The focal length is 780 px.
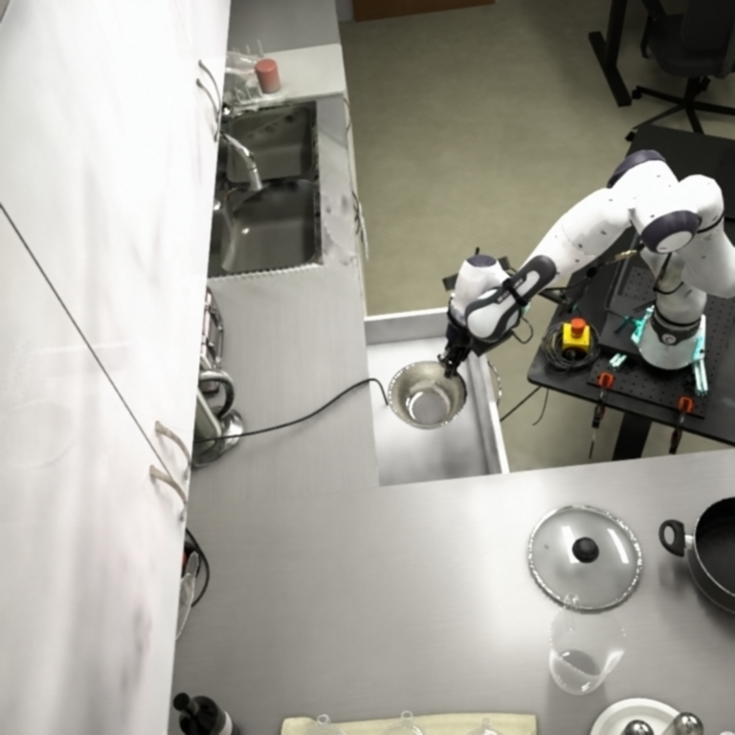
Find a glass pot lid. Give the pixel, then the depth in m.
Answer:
(556, 545), 1.757 m

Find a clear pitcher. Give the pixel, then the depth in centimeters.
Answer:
[581, 650], 163.2 centimeters

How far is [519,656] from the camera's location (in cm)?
164.8

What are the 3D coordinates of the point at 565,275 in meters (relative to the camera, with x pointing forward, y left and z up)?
(1.604, -0.408, 0.191)

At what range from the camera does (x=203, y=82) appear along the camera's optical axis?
6.291ft

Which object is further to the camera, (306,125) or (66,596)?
(306,125)

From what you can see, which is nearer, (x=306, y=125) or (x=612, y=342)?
(x=612, y=342)

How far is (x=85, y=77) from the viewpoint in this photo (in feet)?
3.702

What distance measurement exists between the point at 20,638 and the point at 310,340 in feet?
4.941

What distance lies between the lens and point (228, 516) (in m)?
1.919

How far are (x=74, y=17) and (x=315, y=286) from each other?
4.259ft

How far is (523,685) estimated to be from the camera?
5.289 ft

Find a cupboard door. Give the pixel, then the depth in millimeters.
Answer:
(165,110), 1537 millimeters

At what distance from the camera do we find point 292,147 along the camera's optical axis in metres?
3.054

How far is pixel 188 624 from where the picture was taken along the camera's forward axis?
176.5 centimetres

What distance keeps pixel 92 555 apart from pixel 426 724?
0.911 metres

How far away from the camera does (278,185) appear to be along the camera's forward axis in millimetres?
2673

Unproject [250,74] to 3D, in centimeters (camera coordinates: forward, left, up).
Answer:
(294.9, 44.5, 111.3)

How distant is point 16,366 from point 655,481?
1.501 metres

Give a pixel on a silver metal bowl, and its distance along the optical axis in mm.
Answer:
(440, 403), 2011 mm

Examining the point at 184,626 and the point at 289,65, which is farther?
the point at 289,65
